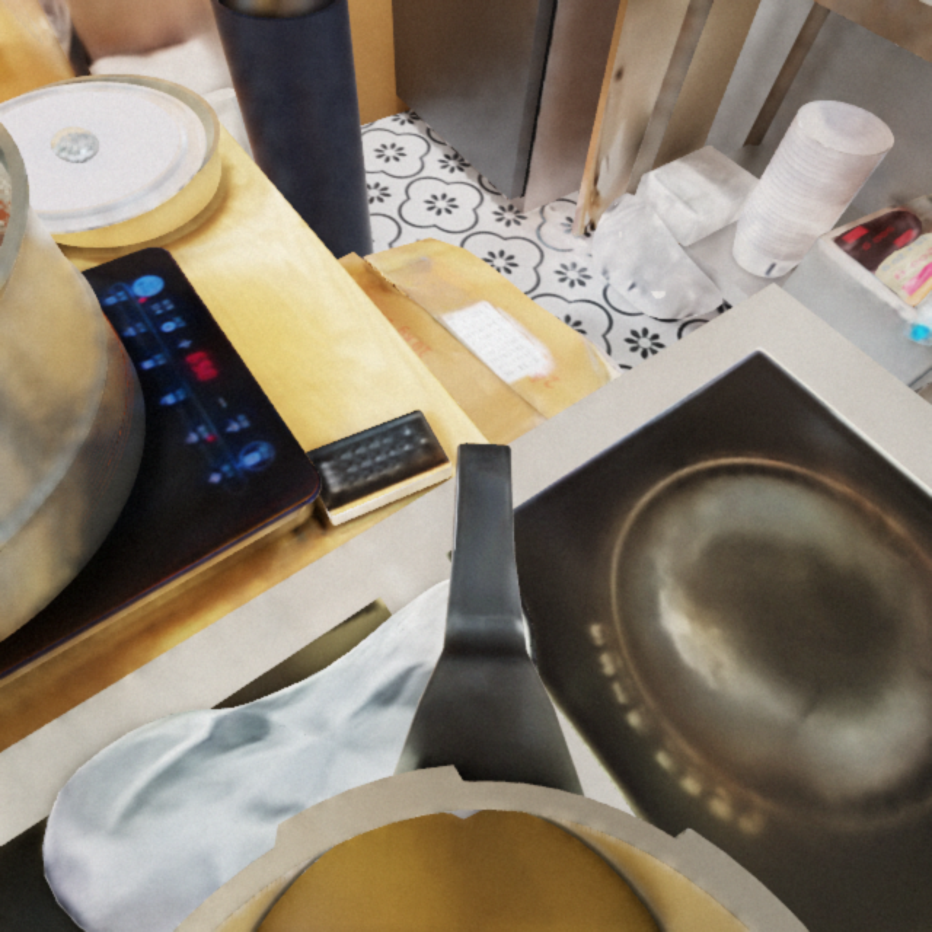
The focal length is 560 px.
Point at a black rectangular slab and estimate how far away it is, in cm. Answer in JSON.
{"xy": [420, 457], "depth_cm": 41.7}
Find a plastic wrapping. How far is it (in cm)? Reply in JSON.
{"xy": [624, 230], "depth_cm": 152.6}
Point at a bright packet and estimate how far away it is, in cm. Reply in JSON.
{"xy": [906, 262], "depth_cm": 106.6}
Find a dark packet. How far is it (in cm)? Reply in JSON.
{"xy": [887, 229], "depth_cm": 109.3}
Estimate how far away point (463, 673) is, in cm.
19.7
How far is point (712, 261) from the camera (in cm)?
140.3
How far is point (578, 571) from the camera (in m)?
0.347
